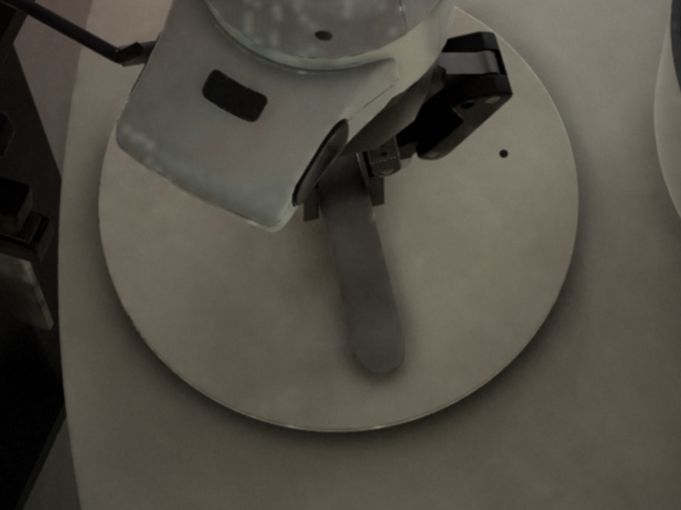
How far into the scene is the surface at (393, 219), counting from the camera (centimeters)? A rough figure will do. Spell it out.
Ninety-nine centimetres.
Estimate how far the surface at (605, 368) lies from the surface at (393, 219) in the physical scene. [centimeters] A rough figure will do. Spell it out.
Eleven centimetres.
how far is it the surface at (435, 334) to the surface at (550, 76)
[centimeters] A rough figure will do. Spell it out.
Fourteen centimetres.
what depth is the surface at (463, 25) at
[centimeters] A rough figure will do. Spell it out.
One hundred one centimetres.
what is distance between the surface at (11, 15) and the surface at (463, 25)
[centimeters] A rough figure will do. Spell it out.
Twenty-one centimetres.
